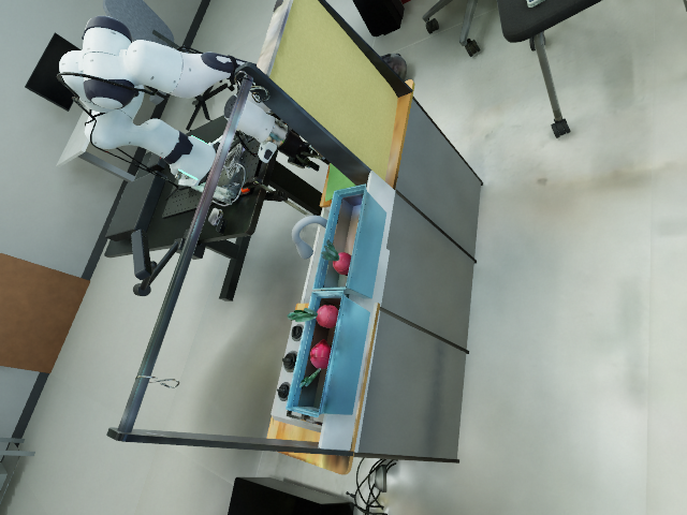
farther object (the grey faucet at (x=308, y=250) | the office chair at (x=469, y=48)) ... the office chair
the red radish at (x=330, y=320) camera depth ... 0.91 m
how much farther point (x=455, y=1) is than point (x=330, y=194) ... 0.89 m
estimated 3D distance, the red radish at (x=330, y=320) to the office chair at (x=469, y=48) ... 1.63 m
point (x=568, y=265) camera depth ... 1.33 m
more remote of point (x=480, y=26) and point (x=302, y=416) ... point (x=480, y=26)
